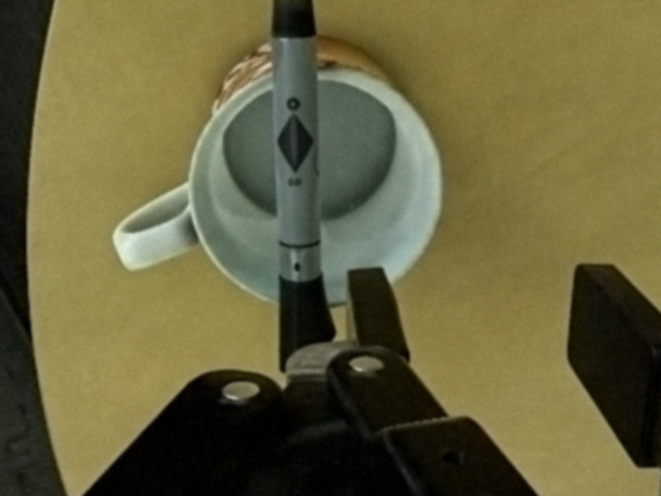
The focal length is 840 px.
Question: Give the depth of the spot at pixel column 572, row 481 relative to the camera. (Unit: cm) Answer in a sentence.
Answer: The photo places the spot at pixel column 572, row 481 at a depth of 46.8 centimeters.

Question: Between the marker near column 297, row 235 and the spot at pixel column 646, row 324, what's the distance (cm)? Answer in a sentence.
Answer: The distance separating the marker near column 297, row 235 and the spot at pixel column 646, row 324 is roughly 16.7 centimeters.

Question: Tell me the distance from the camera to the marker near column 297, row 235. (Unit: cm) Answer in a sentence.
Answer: Along the camera's viewing axis, the marker near column 297, row 235 is 29.3 centimeters out.

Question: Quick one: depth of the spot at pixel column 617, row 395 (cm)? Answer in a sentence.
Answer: The depth of the spot at pixel column 617, row 395 is 14.6 centimeters.

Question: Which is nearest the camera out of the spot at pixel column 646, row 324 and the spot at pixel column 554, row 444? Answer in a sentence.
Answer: Of the spot at pixel column 646, row 324 and the spot at pixel column 554, row 444, the camera is closer to the spot at pixel column 646, row 324.

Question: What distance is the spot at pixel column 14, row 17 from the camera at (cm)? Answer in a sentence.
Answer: Relative to the camera, the spot at pixel column 14, row 17 sits at a depth of 105.1 centimeters.

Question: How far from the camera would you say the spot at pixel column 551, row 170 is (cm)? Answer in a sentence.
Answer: The depth of the spot at pixel column 551, row 170 is 40.4 centimeters.

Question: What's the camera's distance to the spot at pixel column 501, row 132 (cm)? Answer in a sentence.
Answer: Measured from the camera, the spot at pixel column 501, row 132 is 39.6 centimeters away.

